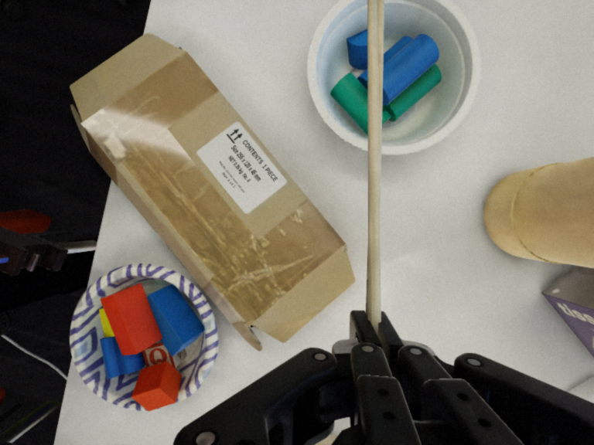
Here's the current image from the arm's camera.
[request] Tell me the distance from the viewpoint to the long red block at x=141, y=334. In cm, please.
[reply] About 29.8 centimetres.
[request] Which has the larger distance to the camera, the chopstick at x=373, y=22 or the brown cardboard box at x=291, y=265?
[reply] The brown cardboard box.
[request] camera to the long blue block at x=184, y=319 distance pls
In cm, please.
[reply] About 31.6 centimetres.
[request] Ranking the red cube at x=154, y=384 and point x=322, y=126 by distance from the camera, which comes out farther?
[reply] Point x=322, y=126.
[request] What's the distance to the blue cylindrical block at x=404, y=68 from the camera position (cm)?
[reply] About 27.8 centimetres.
